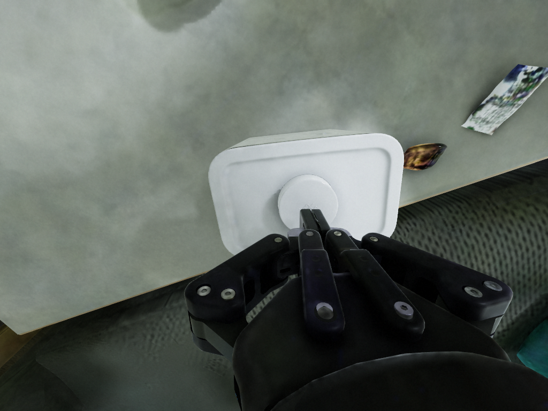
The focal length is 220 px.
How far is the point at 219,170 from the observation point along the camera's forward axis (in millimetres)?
184

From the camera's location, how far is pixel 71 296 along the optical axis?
0.44m

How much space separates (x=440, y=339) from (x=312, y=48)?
1.072 feet

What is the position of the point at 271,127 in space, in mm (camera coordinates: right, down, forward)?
(-3, -113, 324)

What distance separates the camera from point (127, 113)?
0.32 metres

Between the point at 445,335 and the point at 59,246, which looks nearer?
the point at 445,335

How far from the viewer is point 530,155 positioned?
0.34m

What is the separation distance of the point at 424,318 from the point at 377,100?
12.32 inches

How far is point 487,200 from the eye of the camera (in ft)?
1.40

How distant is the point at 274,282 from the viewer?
122 mm

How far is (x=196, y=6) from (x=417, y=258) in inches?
13.87

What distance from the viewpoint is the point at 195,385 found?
0.64 meters

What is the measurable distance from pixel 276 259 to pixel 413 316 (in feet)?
0.21

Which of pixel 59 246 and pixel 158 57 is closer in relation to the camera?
pixel 158 57

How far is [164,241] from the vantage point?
0.40 m

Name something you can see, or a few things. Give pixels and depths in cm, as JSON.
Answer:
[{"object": "dark brown snack packet", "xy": [423, 156], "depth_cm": 30.3}, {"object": "white patterned packet", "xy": [489, 113], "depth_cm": 30.6}]

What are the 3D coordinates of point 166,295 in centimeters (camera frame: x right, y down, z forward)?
(-28.2, 23.7, 58.7)

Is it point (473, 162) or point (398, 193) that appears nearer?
point (398, 193)
